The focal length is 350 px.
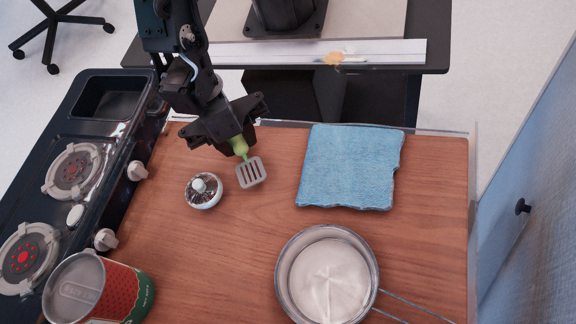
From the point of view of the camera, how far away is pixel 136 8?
271 mm

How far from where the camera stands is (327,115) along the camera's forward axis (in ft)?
3.019

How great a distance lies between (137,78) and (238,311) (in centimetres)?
35.3

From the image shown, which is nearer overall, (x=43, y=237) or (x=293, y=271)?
(x=293, y=271)

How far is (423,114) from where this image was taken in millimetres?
1232

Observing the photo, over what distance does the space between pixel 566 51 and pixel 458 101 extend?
72.2cm

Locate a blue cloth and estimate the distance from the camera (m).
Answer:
[366, 182], 0.378 m

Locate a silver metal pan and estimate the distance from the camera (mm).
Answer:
(335, 281), 346 mm

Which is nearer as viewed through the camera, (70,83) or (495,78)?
(495,78)

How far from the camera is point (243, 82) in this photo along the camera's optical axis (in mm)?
799

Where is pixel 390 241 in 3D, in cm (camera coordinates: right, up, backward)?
(10.3, -8.0, -35.3)

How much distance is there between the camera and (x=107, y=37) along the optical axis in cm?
193.7

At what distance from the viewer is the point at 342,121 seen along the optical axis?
108.7 centimetres

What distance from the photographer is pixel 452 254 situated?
334mm

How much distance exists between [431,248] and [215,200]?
234 millimetres

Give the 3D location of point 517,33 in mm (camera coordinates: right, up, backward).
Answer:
(850, 477, -1298)

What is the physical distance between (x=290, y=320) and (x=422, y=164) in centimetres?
21.4

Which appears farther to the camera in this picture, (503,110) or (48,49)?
(48,49)

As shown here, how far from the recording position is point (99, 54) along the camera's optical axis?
1.879 meters
